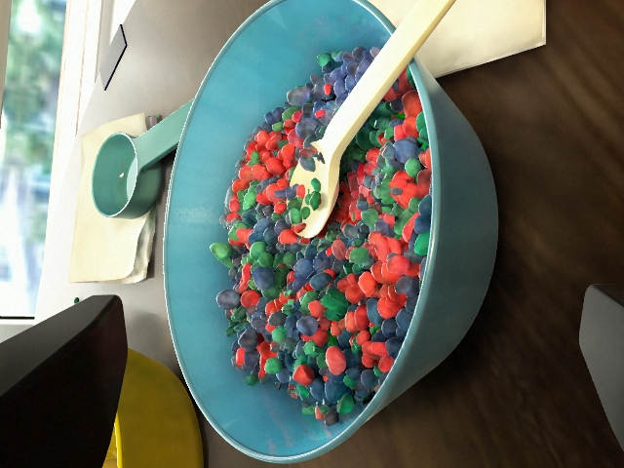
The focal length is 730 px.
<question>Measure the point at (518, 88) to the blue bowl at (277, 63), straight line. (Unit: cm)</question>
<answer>About 10.3 cm.</answer>
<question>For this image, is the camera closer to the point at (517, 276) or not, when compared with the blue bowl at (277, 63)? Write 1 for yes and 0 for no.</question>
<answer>1</answer>
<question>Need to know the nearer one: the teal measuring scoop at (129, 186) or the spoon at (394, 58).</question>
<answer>The spoon.</answer>
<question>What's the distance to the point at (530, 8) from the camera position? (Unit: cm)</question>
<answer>About 26.4 cm.</answer>
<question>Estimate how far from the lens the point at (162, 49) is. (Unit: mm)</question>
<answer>About 526 mm.</answer>
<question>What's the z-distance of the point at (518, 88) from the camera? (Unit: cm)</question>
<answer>About 26.9 cm.</answer>
